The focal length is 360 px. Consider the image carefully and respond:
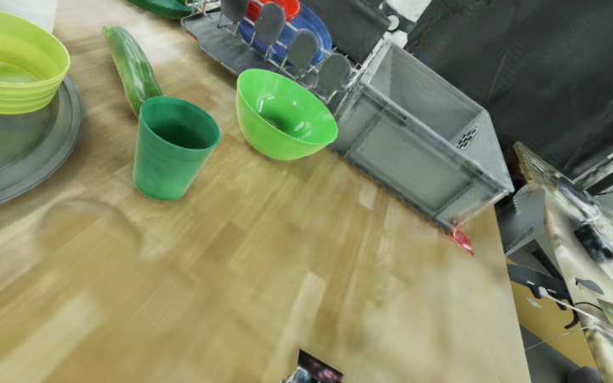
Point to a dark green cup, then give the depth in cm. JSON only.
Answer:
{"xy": [165, 150], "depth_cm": 30.6}

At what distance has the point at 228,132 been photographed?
0.502 m

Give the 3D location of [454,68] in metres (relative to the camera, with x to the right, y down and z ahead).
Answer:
(0.575, -0.481, 1.464)

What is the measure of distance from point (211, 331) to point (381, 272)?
25.0 centimetres

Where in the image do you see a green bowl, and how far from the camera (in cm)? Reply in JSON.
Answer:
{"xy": [300, 135], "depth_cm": 56.7}

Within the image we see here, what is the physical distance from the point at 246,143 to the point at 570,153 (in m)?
1.576

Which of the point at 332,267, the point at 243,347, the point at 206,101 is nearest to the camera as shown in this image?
the point at 243,347

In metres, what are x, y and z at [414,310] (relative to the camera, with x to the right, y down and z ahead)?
(0.135, 0.151, 0.453)

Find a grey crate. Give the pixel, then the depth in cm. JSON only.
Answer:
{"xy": [398, 97], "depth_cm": 90.7}

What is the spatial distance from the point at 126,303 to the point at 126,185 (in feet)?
0.418

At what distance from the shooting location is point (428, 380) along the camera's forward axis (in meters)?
0.386

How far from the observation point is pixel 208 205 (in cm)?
39.0

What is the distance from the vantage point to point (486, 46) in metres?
1.398

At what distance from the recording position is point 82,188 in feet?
1.057

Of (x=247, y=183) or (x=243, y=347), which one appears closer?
(x=243, y=347)

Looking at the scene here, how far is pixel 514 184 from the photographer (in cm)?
169.1

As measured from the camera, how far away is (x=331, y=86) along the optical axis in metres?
0.575

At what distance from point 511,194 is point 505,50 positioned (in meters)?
0.662

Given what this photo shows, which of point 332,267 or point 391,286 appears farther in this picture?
point 391,286

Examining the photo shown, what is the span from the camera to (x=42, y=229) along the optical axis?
0.278 metres
